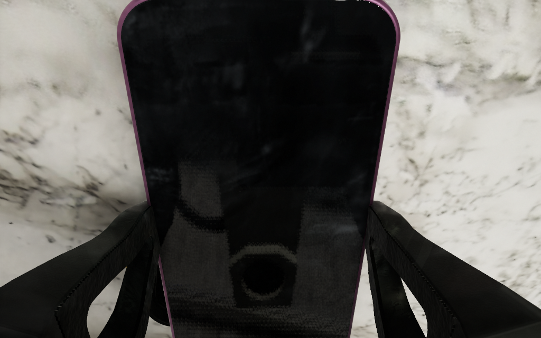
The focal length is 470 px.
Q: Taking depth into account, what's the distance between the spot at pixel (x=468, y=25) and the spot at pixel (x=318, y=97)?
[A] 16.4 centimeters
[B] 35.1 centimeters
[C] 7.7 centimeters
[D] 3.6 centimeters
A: C
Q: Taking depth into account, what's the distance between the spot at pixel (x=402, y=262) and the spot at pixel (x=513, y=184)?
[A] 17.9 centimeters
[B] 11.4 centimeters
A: B
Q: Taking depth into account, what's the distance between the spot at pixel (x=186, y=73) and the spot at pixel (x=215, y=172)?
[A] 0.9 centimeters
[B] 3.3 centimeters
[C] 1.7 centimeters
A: B
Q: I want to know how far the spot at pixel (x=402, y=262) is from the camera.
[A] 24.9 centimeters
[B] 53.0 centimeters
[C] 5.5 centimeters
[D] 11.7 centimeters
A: D
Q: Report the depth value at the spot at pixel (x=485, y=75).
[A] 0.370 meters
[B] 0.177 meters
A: B
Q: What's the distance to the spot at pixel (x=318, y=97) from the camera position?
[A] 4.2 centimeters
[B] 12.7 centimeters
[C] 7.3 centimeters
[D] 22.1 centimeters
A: B
